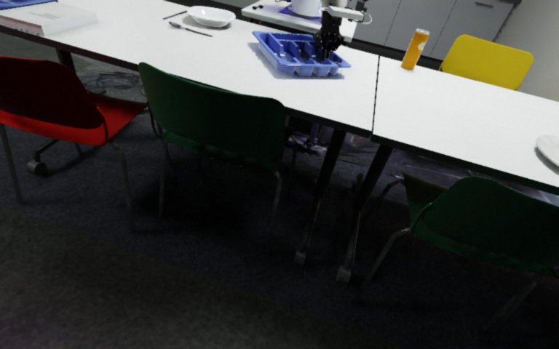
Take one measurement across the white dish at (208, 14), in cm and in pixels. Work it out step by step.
Physical size ~ 19.2 cm
Edge pixels: (187, 13), (232, 19)
Apparent size = sqrt((232 - 187)**2 + (19 - 13)**2) = 45 px
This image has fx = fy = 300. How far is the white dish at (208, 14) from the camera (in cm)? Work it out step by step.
Depth = focal length * physical size / apparent size = 300 * 19.2 / 45 = 128.0 cm
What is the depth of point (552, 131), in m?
1.05
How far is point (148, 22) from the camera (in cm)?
123.4
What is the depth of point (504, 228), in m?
0.76
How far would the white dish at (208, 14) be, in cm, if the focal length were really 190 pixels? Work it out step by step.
Depth = focal length * physical size / apparent size = 190 * 19.2 / 45 = 81.1 cm
